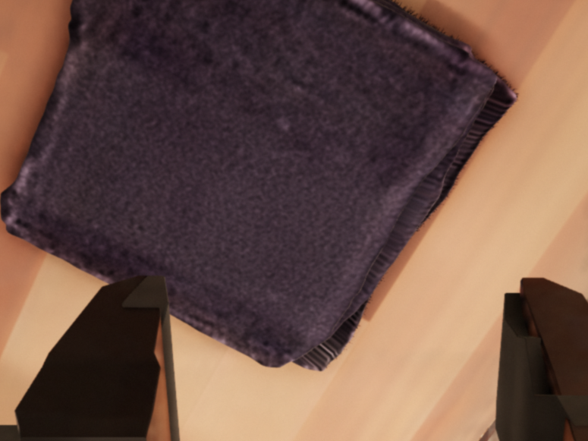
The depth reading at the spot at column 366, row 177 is 0.243 meters.
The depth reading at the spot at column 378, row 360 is 0.282 meters.
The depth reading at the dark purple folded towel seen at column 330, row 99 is 0.236 meters.
